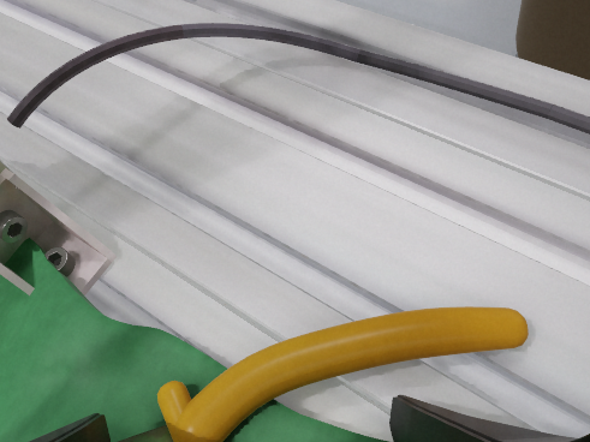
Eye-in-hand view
Q: how far behind the spot at pixel column 478, row 317, depth-wise, is the spot at pixel column 123, row 49 (inches)?
A: 1.7
Q: how far behind the pliers @ column 331, row 353, depth-wise, is the spot at pixel column 532, row 107 (inches)?
A: 1.6
Q: How far are the spot at pixel column 143, row 419 and the pliers @ column 331, row 353 from each other (inches)?
A: 2.2
Q: What depth would a depth sensor at the camera report for the spot at pixel column 87, row 320 (inches)?
A: 7.2
Q: Find the distance between the spot at pixel column 61, row 216 and the camera. Report lengths in inches.
A: 7.9
